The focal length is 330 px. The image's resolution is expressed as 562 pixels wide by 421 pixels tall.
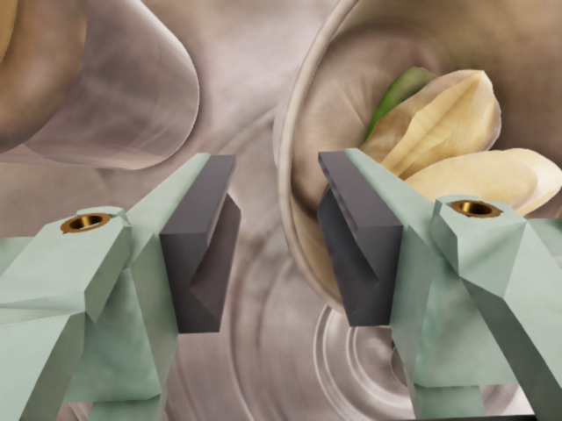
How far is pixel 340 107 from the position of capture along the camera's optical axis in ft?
0.549

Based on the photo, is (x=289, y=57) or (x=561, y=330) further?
(x=289, y=57)

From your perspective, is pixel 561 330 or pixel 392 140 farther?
pixel 392 140

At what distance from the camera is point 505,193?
0.116 metres

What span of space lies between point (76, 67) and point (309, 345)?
0.209 meters

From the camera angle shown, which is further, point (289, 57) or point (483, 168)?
point (289, 57)

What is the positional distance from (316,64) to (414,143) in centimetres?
7.5

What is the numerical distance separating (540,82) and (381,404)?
0.222 metres

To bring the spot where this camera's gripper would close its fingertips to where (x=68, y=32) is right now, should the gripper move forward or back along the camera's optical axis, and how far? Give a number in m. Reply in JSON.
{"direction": "forward", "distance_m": 0.022}

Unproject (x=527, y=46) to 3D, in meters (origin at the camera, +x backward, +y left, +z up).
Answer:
(-0.144, -0.108, 0.073)

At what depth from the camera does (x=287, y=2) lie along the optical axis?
0.811ft

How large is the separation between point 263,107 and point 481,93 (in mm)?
156

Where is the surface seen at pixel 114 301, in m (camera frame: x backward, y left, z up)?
(-0.043, 0.022, -0.012)

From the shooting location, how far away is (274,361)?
0.772ft

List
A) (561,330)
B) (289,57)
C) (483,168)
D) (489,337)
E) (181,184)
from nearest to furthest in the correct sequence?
(561,330) → (489,337) → (181,184) → (483,168) → (289,57)

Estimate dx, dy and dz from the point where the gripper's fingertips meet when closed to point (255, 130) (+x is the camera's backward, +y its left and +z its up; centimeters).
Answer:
(-12.9, 1.7, 5.0)

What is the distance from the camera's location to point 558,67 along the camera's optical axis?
0.466 feet

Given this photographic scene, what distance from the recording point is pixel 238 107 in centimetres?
25.8

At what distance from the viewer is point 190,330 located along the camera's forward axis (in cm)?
6.1

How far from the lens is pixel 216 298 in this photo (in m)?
0.064

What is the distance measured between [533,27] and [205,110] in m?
0.207

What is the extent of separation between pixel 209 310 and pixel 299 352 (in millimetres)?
194

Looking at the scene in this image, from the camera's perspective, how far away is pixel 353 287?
0.064 meters

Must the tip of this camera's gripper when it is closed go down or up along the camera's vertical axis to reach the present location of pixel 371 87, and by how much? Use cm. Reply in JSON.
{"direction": "up", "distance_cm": 5.7}

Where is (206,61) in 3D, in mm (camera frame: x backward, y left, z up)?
(-258, 58, 117)

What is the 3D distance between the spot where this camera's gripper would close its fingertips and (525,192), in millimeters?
96

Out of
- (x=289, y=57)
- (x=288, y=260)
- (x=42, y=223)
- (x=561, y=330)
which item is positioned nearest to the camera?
(x=561, y=330)
